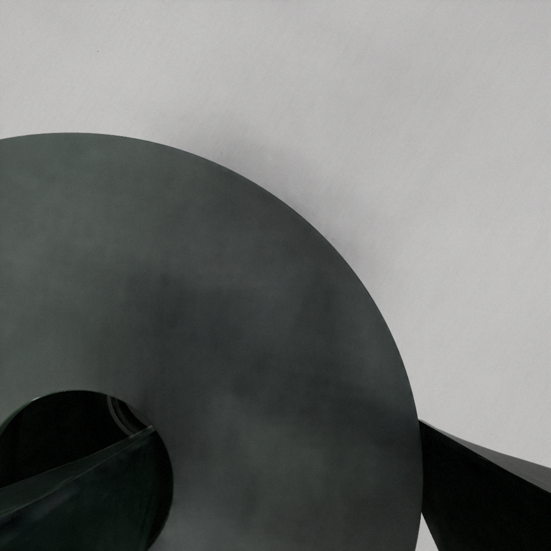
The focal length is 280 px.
Operator: Looking at this photo, is the spot at 0,363 or the spot at 104,53 farther from where the picture was taken?
Robot: My answer is the spot at 104,53.
Operator: is the spot at 48,147 nearer to camera compared to the spot at 373,287
True or false?
Robot: true
Operator: Distance of the spot at 226,282 from camera < 200mm? True or false?
Robot: true
